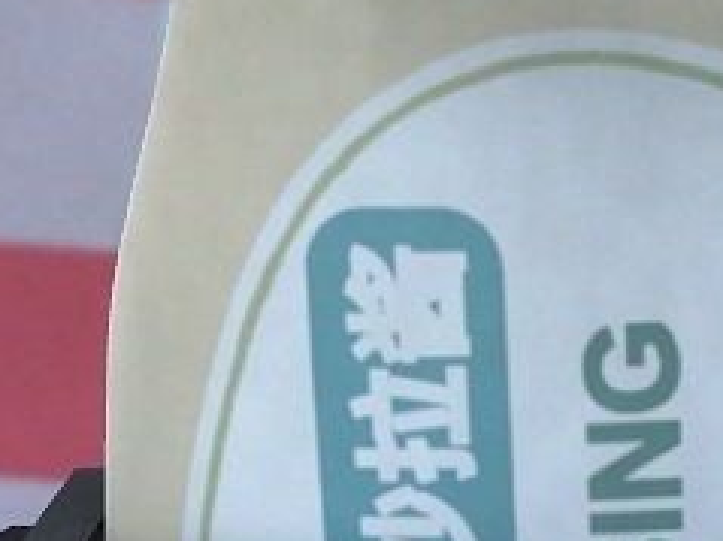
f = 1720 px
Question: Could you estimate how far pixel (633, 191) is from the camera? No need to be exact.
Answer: About 11 centimetres

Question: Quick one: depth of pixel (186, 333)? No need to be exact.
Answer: About 12 centimetres

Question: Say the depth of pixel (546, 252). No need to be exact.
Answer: About 11 centimetres

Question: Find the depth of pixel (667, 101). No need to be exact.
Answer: About 11 centimetres

